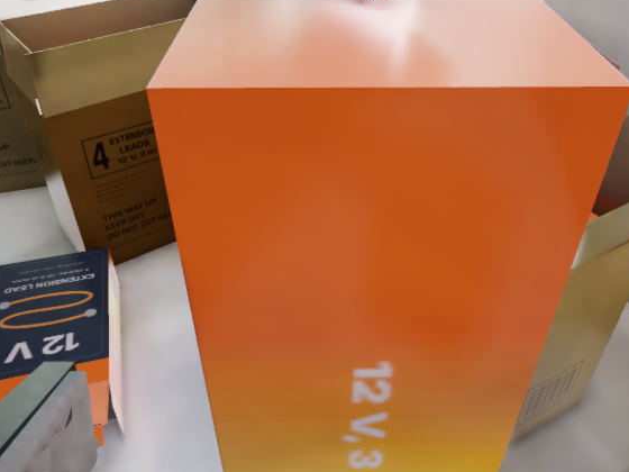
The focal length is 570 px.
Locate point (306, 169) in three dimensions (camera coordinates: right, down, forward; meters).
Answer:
(-0.001, -0.008, 0.067)

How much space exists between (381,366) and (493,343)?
0.057 ft

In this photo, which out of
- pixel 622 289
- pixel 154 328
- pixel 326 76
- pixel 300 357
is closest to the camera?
pixel 326 76

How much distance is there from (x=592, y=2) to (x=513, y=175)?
600mm

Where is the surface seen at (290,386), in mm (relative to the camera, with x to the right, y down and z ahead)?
(-4, 24, 92)

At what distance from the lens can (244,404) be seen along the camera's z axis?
0.095m

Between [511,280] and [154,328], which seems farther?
[154,328]

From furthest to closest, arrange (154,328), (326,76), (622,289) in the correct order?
1. (154,328)
2. (622,289)
3. (326,76)

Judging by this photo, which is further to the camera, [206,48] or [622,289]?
[622,289]

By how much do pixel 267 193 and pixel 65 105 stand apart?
1.747 feet

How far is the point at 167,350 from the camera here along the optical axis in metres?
0.560

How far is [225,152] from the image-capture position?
6.6cm

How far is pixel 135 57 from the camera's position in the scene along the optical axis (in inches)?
21.88

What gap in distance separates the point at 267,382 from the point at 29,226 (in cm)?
72.3

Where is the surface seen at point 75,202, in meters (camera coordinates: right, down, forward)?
(-0.246, -0.034, 0.592)

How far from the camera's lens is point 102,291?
1.806ft

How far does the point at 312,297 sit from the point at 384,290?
0.010m

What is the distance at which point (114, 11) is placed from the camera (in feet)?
2.069

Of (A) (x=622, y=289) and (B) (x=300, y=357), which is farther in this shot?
(A) (x=622, y=289)

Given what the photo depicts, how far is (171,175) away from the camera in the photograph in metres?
0.068

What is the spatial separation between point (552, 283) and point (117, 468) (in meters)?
0.465

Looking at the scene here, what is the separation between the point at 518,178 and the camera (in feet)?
0.223

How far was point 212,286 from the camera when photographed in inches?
3.10
